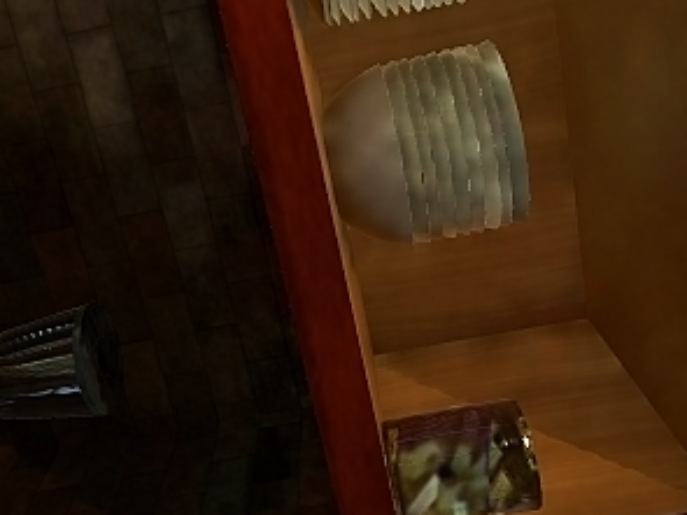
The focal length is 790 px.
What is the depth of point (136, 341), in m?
0.919
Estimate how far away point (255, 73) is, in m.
0.446
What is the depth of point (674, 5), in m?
0.515
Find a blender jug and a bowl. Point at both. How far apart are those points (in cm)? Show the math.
Blender jug: at (54, 385), depth ~ 70.9 cm
Bowl: at (369, 115), depth ~ 60.9 cm
Gap in the image plane ~ 35.9 cm
Depth gap = 70.9 - 60.9 = 10.0 cm
Straight-line distance = sqrt(gap in the image plane**2 + depth gap**2) = sqrt(35.9**2 + 10.0**2) = 37.3 cm
